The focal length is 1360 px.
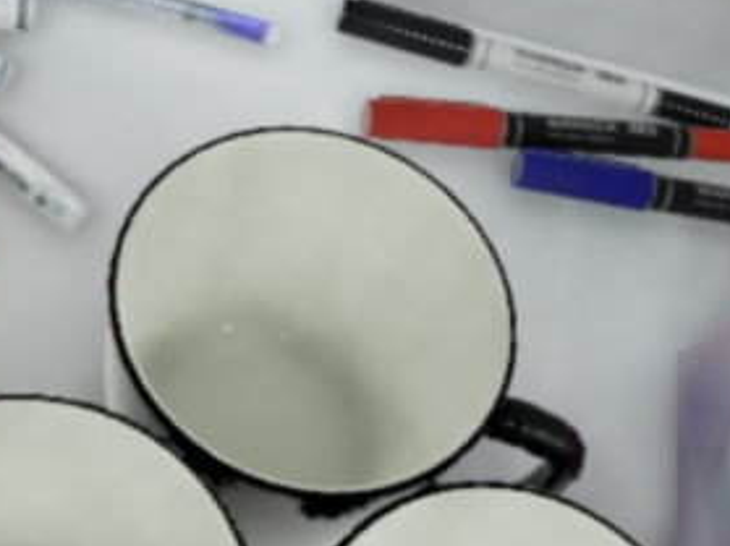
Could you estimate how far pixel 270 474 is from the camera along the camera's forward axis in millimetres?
369

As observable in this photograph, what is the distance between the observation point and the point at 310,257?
36.4 cm

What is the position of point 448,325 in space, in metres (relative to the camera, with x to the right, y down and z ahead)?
(0.021, 0.013, 0.341)

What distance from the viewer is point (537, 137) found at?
44.4cm

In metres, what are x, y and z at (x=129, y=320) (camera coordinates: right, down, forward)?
(-0.058, 0.012, 0.334)

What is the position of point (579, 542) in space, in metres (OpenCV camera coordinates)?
(0.047, 0.059, 0.302)

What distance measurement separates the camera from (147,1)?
1.424ft

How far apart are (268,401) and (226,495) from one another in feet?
0.291

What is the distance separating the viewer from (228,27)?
439 millimetres

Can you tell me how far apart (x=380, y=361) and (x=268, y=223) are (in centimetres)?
5.2

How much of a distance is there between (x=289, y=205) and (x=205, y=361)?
5.9 centimetres

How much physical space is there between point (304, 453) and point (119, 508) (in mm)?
81

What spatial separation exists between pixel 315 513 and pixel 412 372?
7.7 centimetres

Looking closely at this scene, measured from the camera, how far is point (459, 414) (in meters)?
0.323

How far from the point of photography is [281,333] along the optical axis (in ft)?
1.272

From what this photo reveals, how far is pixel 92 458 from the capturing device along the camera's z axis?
290 millimetres

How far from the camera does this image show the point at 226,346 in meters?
0.384
